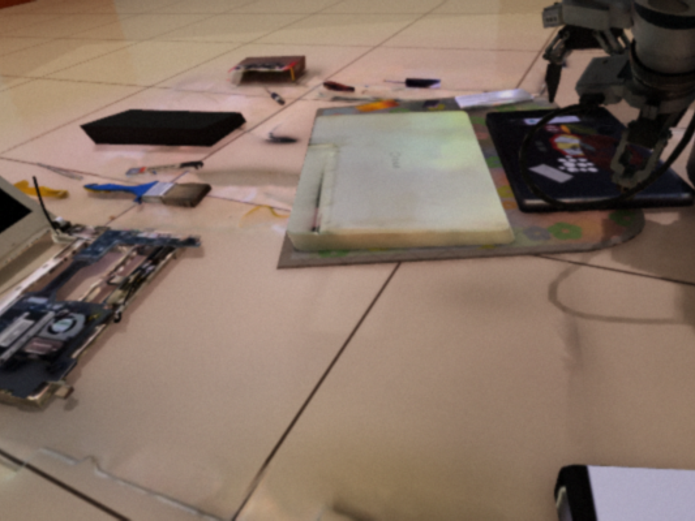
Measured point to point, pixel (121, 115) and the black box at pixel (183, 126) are 180 mm apart.
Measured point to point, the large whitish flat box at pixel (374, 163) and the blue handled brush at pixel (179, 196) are 277 mm apart.
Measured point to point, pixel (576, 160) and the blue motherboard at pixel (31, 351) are 667 mm apart.
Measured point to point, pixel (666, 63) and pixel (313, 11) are 1643 mm apart.
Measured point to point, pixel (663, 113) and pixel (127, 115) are 853 mm apart.
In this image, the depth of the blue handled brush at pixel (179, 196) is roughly 729 mm.
